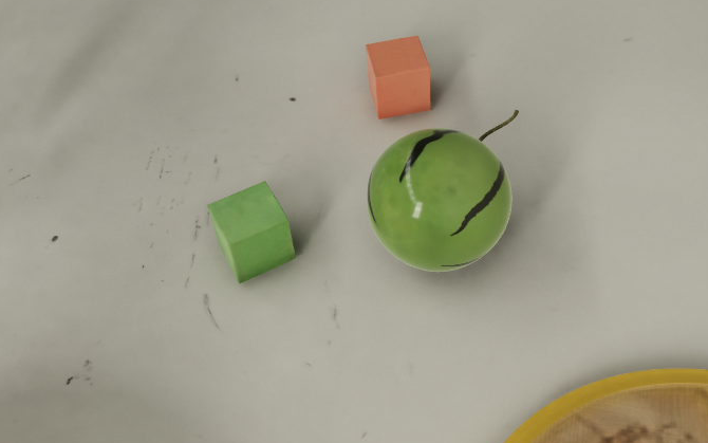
(1) Farther one, the orange cube at (407, 86) or the spot at pixel (294, 390)? Tell me briefly.
Solution: I'd go with the orange cube at (407, 86).
(2) Am I right that the spot at pixel (531, 159) is closer to the camera than the green toy watermelon at (451, 211), or not?
Solution: no
(3) Between the orange cube at (407, 86) and the spot at pixel (3, 302), what's the distance? Tell me briefly.
Solution: About 26.8 cm apart.
(4) Out of the spot at pixel (164, 154) and the spot at pixel (441, 218), which one is the farther away? Tell me briefly.
Solution: The spot at pixel (164, 154) lies farther out.
